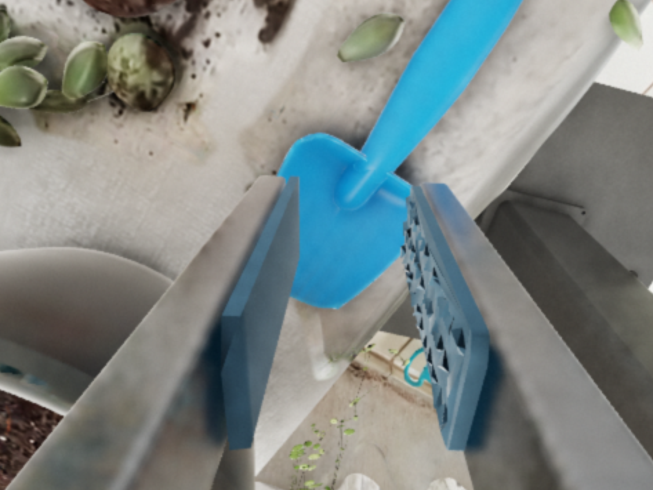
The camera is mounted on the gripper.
From the spot at pixel (544,302) to the short loose leaf at pixel (624,10) it is 17 inches.
Measured point to point, the blue plastic trowel at pixel (358,216) and the spot at pixel (55,369) are 5 inches apart.
Along the camera's viewing axis, the short loose leaf at pixel (624,10) is 6 inches out.
Measured in 3D, the distance from the spot at pixel (181,15) to the green succulent cutting at pixel (137,55) is 1 inch.
From where the picture was taken, the green succulent cutting at pixel (137,55) is about 7 inches away.
The distance of the spot at pixel (115,431) from the spot at pixel (83,175) is about 9 inches.
The distance from the camera to the blue plastic trowel at pixel (358,216) is 8 inches.
